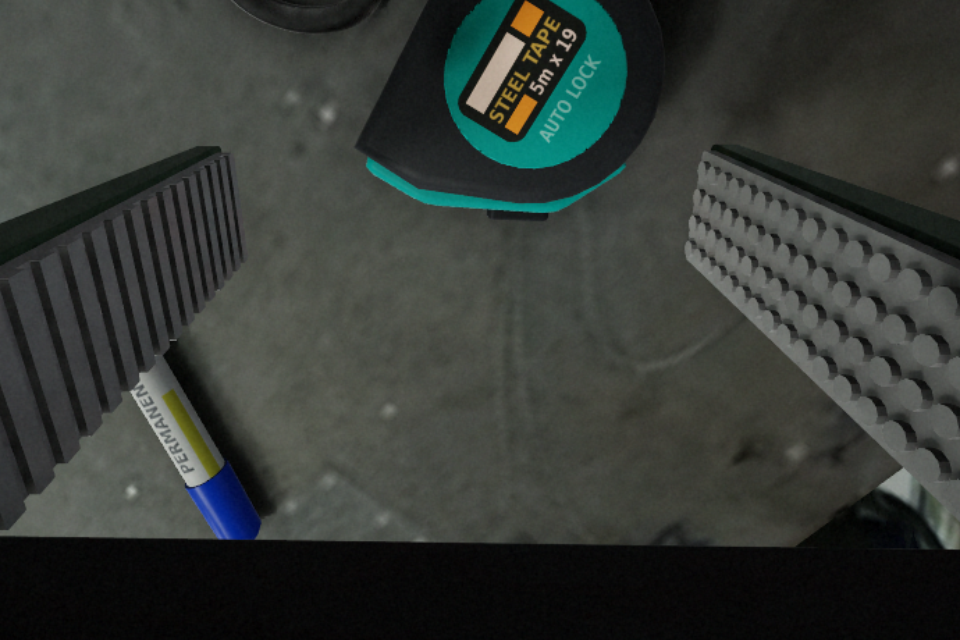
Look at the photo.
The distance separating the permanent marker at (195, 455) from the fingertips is 6.5 inches.
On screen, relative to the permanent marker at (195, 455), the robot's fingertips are higher.
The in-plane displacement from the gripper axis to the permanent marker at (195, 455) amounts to 3.9 inches to the left and 4.8 inches down.
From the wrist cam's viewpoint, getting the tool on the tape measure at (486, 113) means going up.
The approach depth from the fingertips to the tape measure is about 1.5 inches.
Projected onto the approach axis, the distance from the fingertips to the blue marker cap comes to 1.8 inches.
